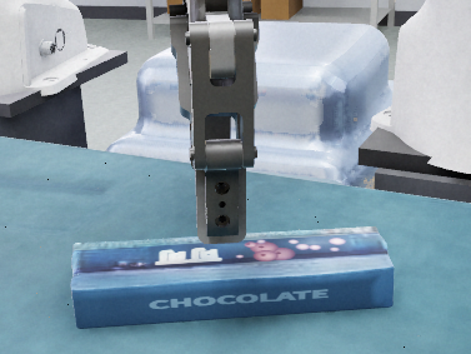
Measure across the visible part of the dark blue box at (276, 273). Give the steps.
Actual size ≈ 15.9 cm
Edge pixels: (71, 286), (393, 267)
Size in the image = √((393 − 71)² + (286 − 267)²) = 323 px
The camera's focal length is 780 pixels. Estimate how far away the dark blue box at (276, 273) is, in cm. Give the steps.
Distance from the camera = focal length × actual size ÷ size in the image = 780 × 15.9 ÷ 323 = 38.4 cm
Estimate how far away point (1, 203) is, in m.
0.55
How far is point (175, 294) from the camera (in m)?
0.39
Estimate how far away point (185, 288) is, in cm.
38.6
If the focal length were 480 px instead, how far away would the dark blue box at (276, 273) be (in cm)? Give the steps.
Distance from the camera = focal length × actual size ÷ size in the image = 480 × 15.9 ÷ 323 = 23.6 cm
